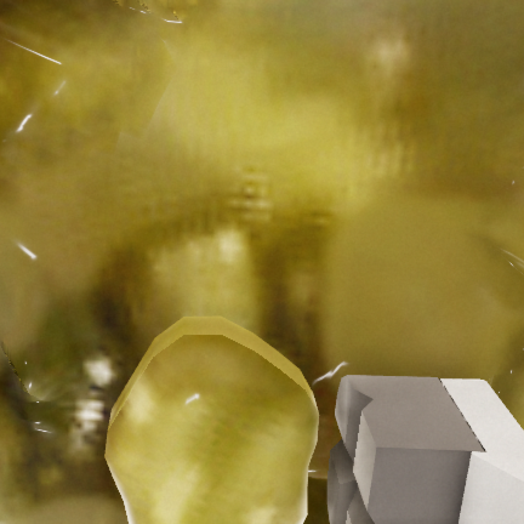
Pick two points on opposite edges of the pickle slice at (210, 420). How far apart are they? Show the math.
Real span ≈ 2.2 cm
Opposite edges: (109, 420), (318, 420)
Span in the image = 318 − 109 = 209 px
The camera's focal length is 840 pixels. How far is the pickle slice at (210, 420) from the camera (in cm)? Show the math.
Distance = focal length × real span / span in the image = 840 × 2.2 / 209 = 8.8 cm
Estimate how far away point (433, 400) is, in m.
0.08
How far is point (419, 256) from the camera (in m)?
0.09
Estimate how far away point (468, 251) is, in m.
0.09
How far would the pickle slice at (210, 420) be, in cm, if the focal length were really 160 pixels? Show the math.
Distance = focal length × real span / span in the image = 160 × 2.2 / 209 = 1.7 cm
